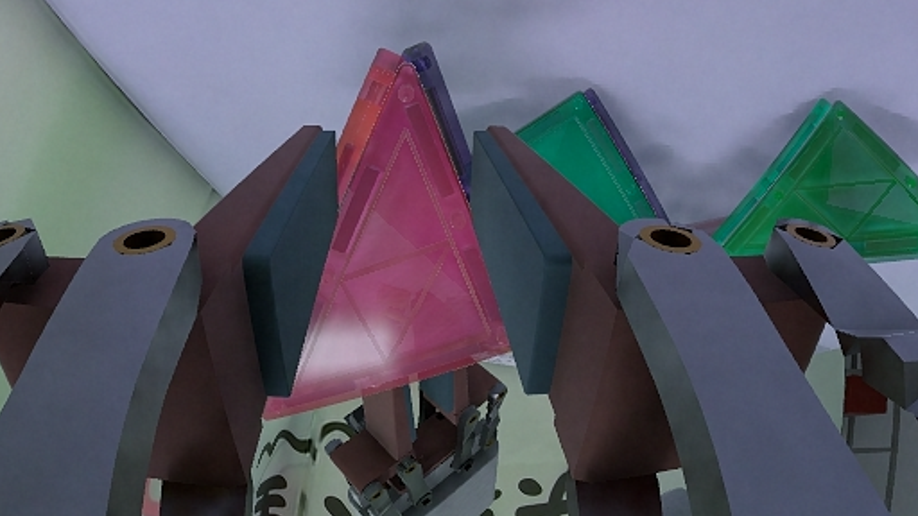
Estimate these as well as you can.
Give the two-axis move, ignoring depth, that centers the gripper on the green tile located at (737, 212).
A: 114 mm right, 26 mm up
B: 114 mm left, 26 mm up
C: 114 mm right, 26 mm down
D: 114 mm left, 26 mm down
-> C
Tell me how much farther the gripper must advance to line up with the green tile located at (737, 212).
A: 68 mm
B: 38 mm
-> B
